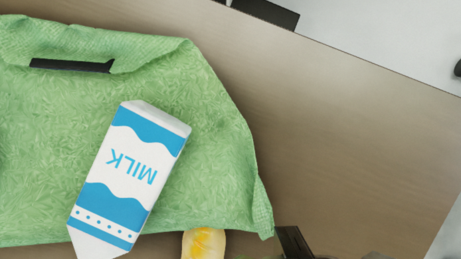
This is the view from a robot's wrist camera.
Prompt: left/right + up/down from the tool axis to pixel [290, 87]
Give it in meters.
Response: right: 0.012 / up: 0.078

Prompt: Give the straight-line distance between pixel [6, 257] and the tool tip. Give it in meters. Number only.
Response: 0.201

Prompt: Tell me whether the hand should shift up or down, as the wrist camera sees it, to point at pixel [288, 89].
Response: up

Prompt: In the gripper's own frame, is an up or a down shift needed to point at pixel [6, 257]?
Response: down

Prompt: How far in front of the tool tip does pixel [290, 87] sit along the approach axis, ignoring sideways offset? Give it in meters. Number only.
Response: 0.062

